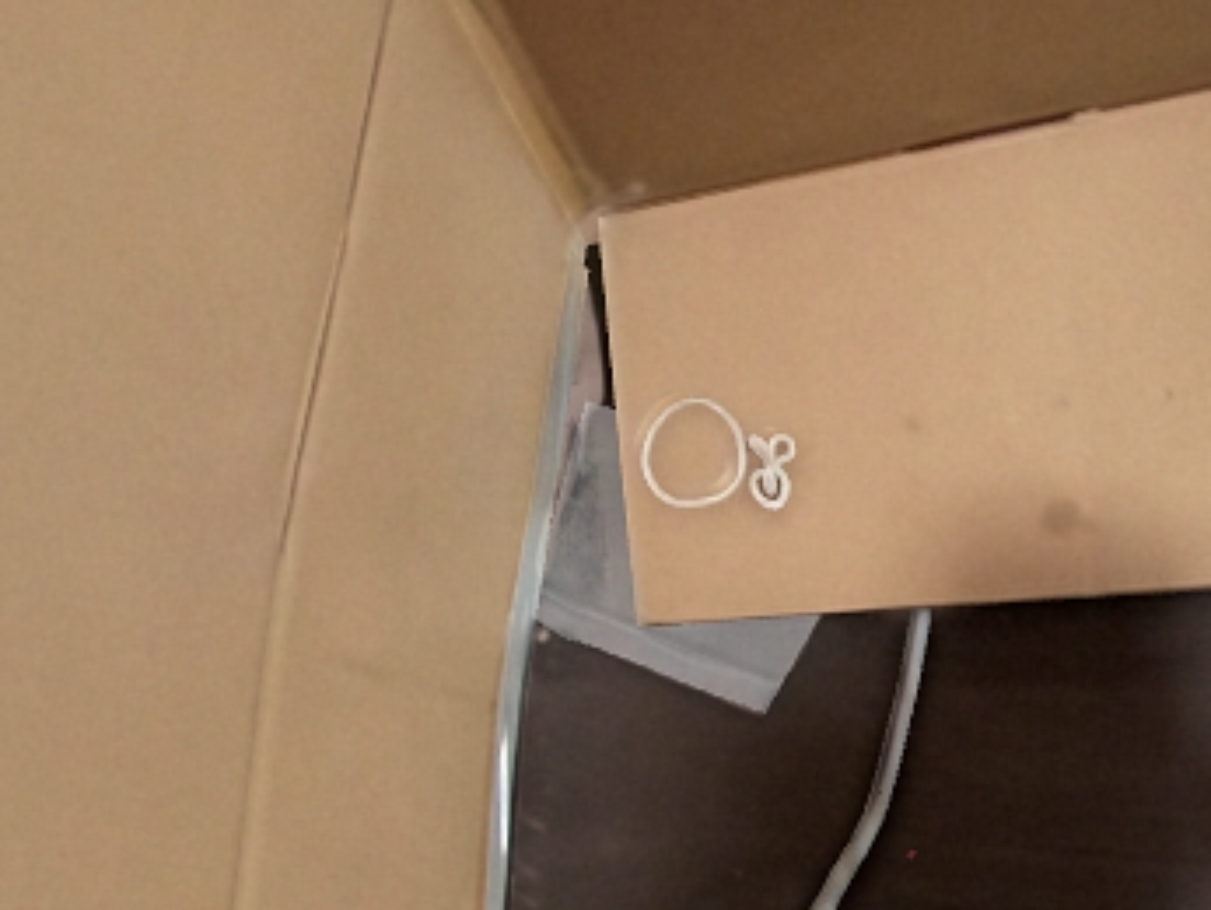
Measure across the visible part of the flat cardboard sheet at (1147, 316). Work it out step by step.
Physical span ~ 18.8 cm
Opposite edges: (1130, 105), (1171, 590)
Apparent span = sqrt((1171 - 1130)**2 + (590 - 105)**2) = 487 px
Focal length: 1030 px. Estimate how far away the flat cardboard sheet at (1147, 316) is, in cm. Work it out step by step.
Depth = focal length * physical span / apparent span = 1030 * 18.8 / 487 = 39.8 cm
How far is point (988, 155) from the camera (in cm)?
41.1
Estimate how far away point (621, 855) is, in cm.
42.4
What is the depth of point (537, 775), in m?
0.44
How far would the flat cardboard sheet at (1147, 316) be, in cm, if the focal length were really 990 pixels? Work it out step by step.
Depth = focal length * physical span / apparent span = 990 * 18.8 / 487 = 38.2 cm
